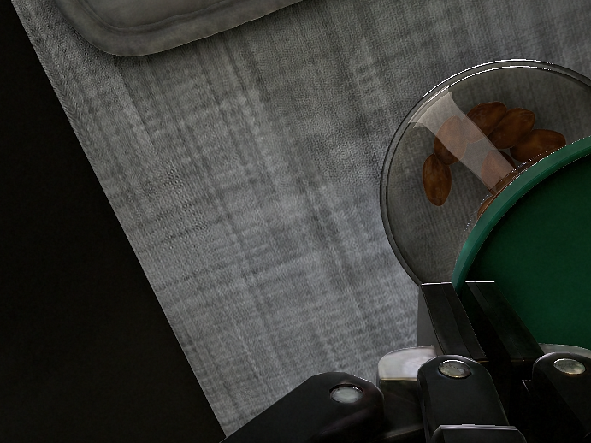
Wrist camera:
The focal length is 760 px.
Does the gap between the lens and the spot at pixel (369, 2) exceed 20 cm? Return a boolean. True
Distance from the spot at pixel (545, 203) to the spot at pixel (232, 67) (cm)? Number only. 15.8
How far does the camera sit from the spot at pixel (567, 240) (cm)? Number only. 16.5
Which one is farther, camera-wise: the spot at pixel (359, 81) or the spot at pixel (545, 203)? spot at pixel (359, 81)
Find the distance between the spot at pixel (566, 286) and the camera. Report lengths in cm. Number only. 16.8
